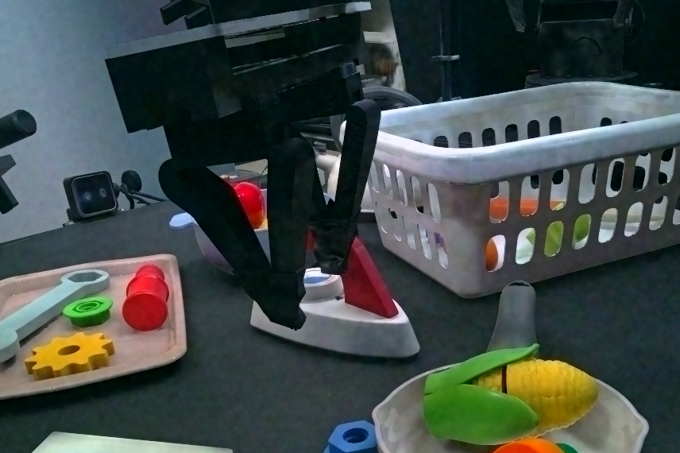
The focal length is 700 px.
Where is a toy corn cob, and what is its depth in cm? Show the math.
Pixel: (481, 408)
Edges: (423, 407), (540, 423)
Apparent size = sqrt((540 - 423)**2 + (423 - 407)**2) = 118 px
Physical size ~ 5.7 cm
Depth = focal length * physical size / apparent size = 700 * 5.7 / 118 = 33.8 cm
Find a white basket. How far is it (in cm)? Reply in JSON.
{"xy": [465, 180], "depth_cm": 44.4}
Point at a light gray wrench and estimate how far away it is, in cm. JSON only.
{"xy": [29, 318], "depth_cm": 49.6}
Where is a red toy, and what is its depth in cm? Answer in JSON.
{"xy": [153, 296], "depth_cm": 49.0}
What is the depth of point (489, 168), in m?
0.441
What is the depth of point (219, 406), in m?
0.404
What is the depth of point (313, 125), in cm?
113.3
